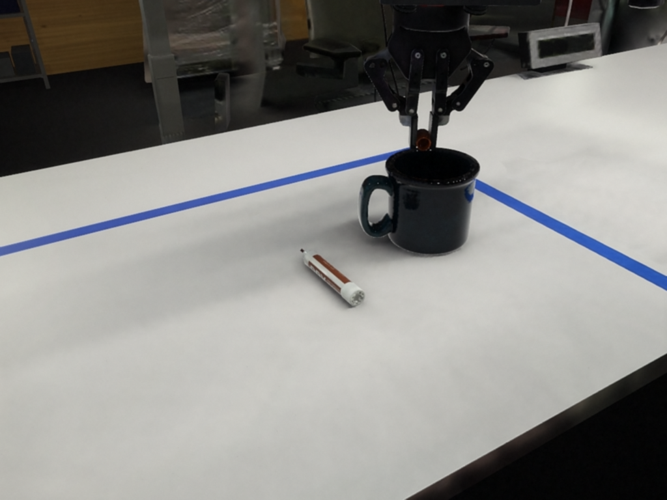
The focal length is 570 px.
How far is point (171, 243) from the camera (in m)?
0.676
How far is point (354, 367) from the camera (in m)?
0.486
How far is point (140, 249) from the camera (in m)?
0.668
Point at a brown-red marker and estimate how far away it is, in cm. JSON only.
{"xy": [313, 257], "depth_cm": 60.8}
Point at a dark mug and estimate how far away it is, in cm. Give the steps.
Pixel: (428, 191)
Opposite edges: (360, 188), (472, 207)
Apparent span = √((472 - 360)² + (207 - 188)²) = 114 px
Physical span ≈ 12.5 cm
Depth = focal length × physical span / apparent span = 570 × 12.5 / 114 = 62.5 cm
